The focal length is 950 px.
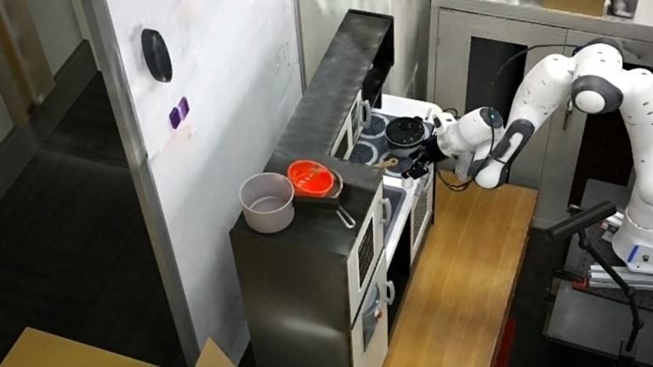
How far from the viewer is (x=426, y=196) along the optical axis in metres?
3.204

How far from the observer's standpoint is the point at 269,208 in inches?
90.76

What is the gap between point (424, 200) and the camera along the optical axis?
10.454ft

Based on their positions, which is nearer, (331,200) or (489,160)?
(331,200)

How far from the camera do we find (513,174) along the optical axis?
3.615m

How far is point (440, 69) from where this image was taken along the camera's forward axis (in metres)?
3.356

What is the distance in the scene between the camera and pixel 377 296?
8.313ft

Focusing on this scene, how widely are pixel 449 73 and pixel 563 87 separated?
3.427 feet

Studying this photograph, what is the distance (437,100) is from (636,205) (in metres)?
1.090

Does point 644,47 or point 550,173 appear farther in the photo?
point 550,173

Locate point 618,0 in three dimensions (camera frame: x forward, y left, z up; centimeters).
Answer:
(293.4, -90.2, 56.6)

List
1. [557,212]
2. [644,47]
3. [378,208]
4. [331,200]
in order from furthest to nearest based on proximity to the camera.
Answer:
[557,212] > [644,47] > [378,208] > [331,200]

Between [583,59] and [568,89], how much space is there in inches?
3.33

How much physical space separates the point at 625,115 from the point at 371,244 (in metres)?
0.703

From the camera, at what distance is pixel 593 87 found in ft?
7.318

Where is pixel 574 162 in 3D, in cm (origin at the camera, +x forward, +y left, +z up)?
(347.0, -90.5, 7.6)

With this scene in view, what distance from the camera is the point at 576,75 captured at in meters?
2.286
